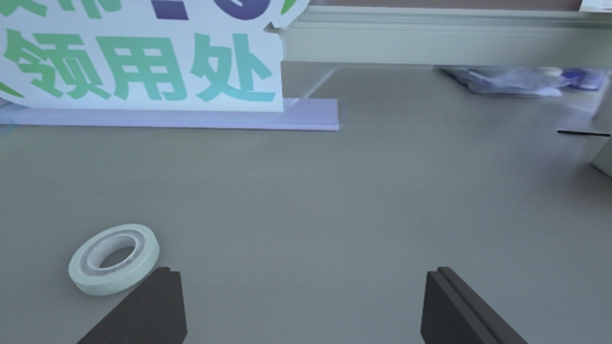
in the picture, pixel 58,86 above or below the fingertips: above
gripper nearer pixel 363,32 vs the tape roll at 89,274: the tape roll
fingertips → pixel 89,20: 38.2 cm
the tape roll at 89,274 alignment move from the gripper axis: 13.5 cm to the left, 4.3 cm down
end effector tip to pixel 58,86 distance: 44.6 cm
